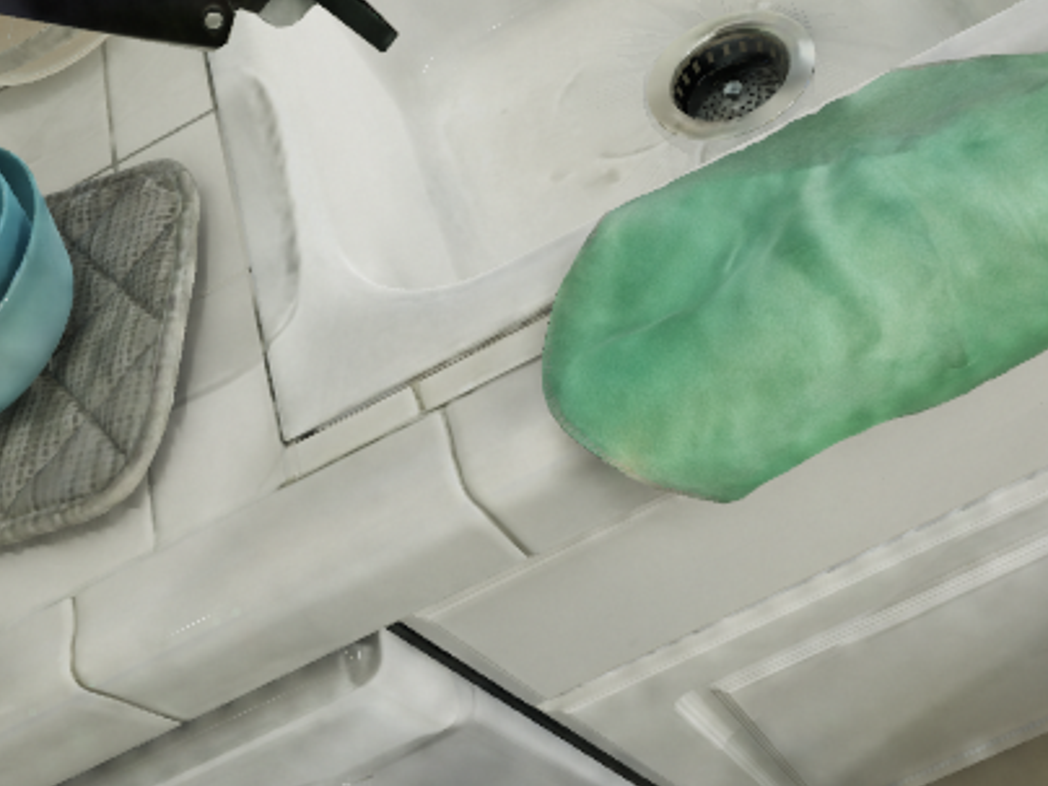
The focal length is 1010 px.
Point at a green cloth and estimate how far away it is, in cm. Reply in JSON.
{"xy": [774, 250], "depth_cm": 31.1}
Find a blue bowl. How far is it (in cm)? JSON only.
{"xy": [45, 273], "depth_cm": 39.4}
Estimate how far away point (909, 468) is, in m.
0.444
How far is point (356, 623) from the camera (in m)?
0.382
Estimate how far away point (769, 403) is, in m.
0.311
